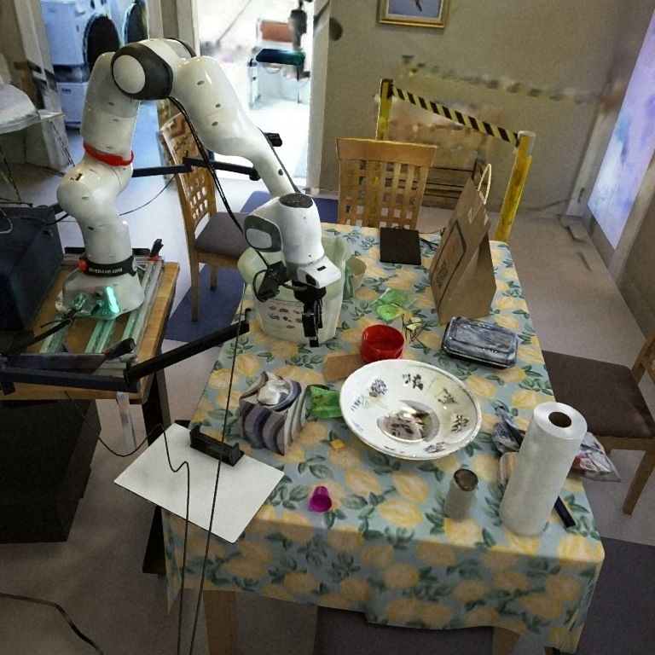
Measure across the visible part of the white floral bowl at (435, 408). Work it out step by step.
Actual size ≈ 32.9 cm
Opposite edges: (340, 409), (480, 409)
Apparent size = 480 - 340 = 140 px
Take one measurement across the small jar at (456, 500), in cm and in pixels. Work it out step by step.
Actual size ≈ 5.2 cm
Opposite edges: (446, 497), (471, 505)
Apparent size = √((471 - 446)² + (505 - 497)²) = 26 px
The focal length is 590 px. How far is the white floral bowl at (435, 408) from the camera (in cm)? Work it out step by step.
Depth = focal length × actual size / apparent size = 590 × 32.9 / 140 = 138.7 cm
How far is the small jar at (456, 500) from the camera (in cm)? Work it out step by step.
Depth = focal length × actual size / apparent size = 590 × 5.2 / 26 = 118.0 cm
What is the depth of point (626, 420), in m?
1.92
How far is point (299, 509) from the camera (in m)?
1.21
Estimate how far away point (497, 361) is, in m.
1.58
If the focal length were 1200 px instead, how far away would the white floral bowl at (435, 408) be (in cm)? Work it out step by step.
Depth = focal length × actual size / apparent size = 1200 × 32.9 / 140 = 282.0 cm
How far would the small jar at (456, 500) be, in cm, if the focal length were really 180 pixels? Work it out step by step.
Depth = focal length × actual size / apparent size = 180 × 5.2 / 26 = 36.0 cm
